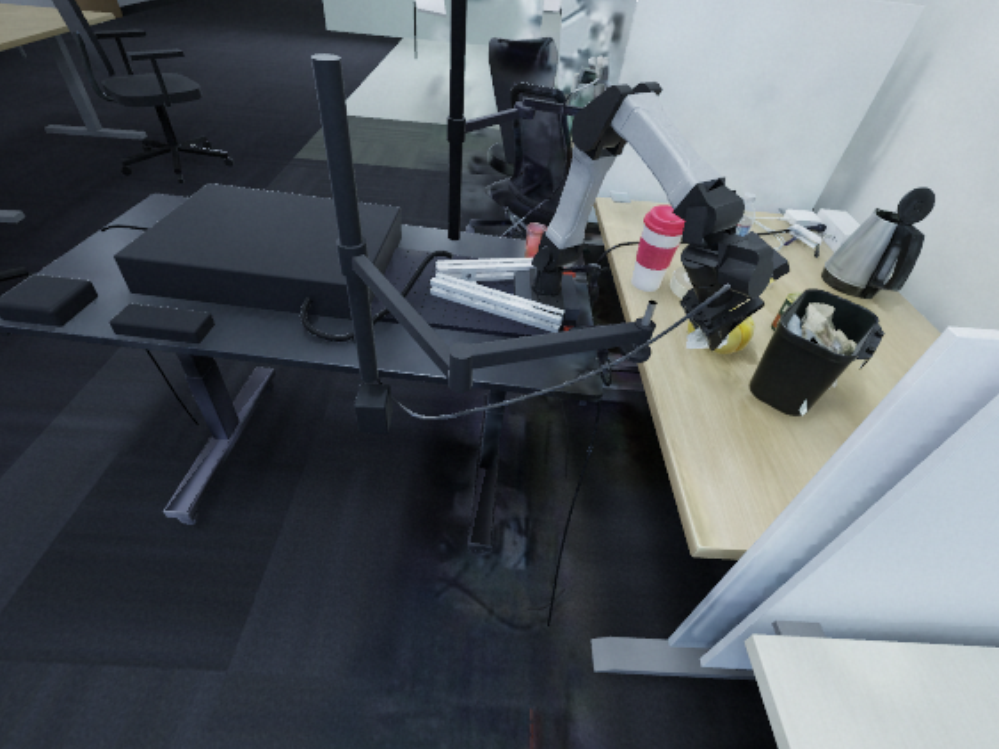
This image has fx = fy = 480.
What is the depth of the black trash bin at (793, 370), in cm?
89.3
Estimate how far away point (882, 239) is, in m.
1.13
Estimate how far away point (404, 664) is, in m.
1.21
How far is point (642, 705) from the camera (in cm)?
118.6
